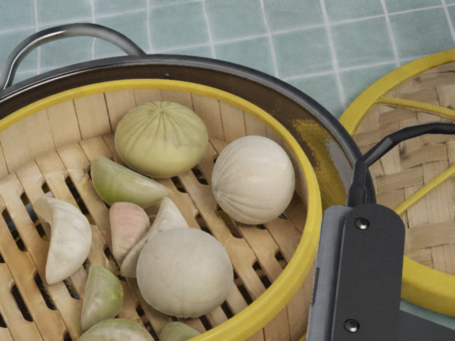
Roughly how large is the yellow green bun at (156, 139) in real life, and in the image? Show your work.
Physical span ≈ 5.4 cm
Edges: (114, 139), (208, 139)
Span in pixels = 208 - 114 = 94 px
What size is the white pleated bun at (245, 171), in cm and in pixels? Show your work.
Physical span ≈ 4.7 cm
Edges: (223, 149), (284, 210)
Span in pixels = sqrt((284 - 223)^2 + (210 - 149)^2) = 86 px
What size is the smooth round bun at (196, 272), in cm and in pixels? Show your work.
Physical span ≈ 5.1 cm
Edges: (136, 272), (233, 272)
Span in pixels = 233 - 136 = 97 px
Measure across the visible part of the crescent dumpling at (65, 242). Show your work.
Physical span ≈ 4.3 cm
Edges: (58, 198), (71, 274)
Span in pixels = sqrt((71 - 58)^2 + (274 - 198)^2) = 77 px
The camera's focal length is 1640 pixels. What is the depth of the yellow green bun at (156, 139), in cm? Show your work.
Depth = focal length * physical span / span in pixels = 1640 * 5.4 / 94 = 94.2 cm
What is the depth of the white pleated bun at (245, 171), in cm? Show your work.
Depth = focal length * physical span / span in pixels = 1640 * 4.7 / 86 = 89.6 cm
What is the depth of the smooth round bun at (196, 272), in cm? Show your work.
Depth = focal length * physical span / span in pixels = 1640 * 5.1 / 97 = 86.2 cm
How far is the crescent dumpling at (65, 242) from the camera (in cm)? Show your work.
Depth = focal length * physical span / span in pixels = 1640 * 4.3 / 77 = 91.6 cm
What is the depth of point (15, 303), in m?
0.896
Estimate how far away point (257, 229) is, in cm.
91.8
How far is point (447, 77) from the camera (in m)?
1.019
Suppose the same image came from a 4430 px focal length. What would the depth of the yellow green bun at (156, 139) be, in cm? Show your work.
Depth = focal length * physical span / span in pixels = 4430 * 5.4 / 94 = 254.5 cm
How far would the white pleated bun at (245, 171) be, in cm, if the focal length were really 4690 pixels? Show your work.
Depth = focal length * physical span / span in pixels = 4690 * 4.7 / 86 = 256.3 cm
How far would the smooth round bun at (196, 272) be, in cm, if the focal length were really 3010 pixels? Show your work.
Depth = focal length * physical span / span in pixels = 3010 * 5.1 / 97 = 158.3 cm
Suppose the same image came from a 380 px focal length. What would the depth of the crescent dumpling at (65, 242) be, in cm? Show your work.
Depth = focal length * physical span / span in pixels = 380 * 4.3 / 77 = 21.2 cm
